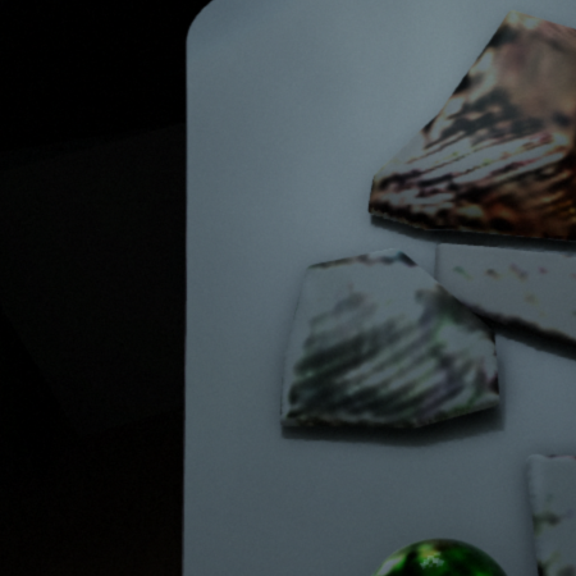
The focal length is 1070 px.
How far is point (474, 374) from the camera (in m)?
0.54
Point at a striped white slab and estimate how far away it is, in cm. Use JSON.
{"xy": [421, 368], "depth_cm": 54.3}
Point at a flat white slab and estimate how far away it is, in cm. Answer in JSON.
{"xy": [539, 288], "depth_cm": 57.8}
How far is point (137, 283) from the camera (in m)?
1.41
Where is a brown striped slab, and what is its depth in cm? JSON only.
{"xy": [494, 140], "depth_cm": 65.4}
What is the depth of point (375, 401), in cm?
53.5
